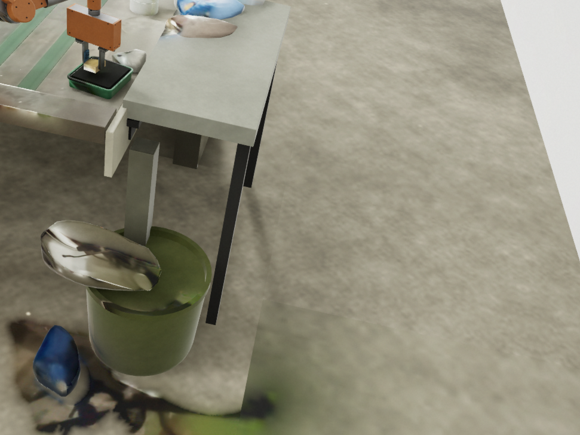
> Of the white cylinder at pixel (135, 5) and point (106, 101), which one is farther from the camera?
the white cylinder at pixel (135, 5)
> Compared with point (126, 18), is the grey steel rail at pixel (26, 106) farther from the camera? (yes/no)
no
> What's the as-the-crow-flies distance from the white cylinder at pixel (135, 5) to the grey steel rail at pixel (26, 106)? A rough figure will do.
around 0.8 meters
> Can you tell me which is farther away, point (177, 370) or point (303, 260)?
point (303, 260)
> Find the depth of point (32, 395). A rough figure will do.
around 2.4 meters
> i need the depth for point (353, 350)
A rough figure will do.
around 2.8 meters
